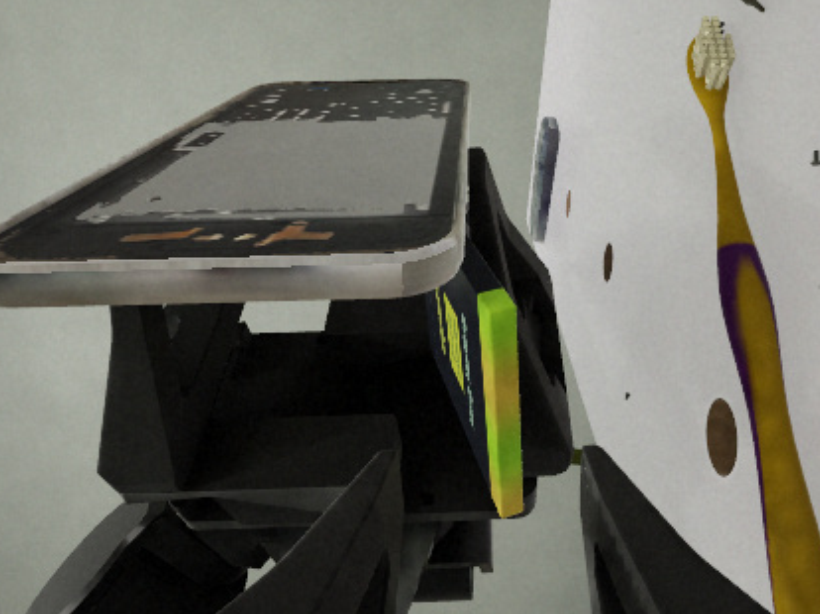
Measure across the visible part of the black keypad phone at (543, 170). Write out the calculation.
Real span ≈ 12.5 cm
Endpoints: (533, 241), (552, 117)
Span in pixels = sqrt((552 - 533)^2 + (241 - 117)^2) = 125 px
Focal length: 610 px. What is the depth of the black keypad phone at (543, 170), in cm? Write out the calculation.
Distance from the camera = focal length * real span / span in pixels = 610 * 12.5 / 125 = 61.0 cm
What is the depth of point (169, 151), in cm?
13.4
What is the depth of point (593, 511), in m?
0.09
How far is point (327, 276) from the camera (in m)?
0.08
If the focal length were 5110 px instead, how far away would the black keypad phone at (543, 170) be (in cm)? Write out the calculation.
Distance from the camera = focal length * real span / span in pixels = 5110 * 12.5 / 125 = 511.0 cm
